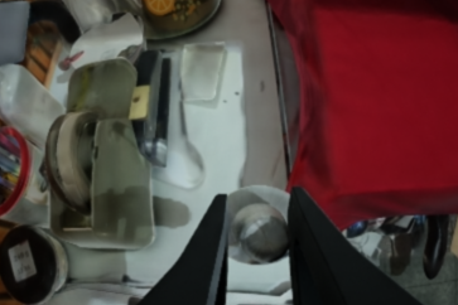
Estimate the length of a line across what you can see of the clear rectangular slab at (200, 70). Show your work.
Physical size ≈ 4.7 cm
Endpoints: (181, 69), (219, 72)
Size in the image = √((219 - 181)² + (72 - 69)²) = 38 px
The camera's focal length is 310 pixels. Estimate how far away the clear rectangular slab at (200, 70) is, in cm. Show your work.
Depth = focal length × physical size / size in the image = 310 × 4.7 / 38 = 38.3 cm
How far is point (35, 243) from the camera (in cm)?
24.5
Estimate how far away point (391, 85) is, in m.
0.231
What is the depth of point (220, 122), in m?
0.335
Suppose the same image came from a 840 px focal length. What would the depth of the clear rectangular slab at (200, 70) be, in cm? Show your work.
Depth = focal length × physical size / size in the image = 840 × 4.7 / 38 = 103.9 cm
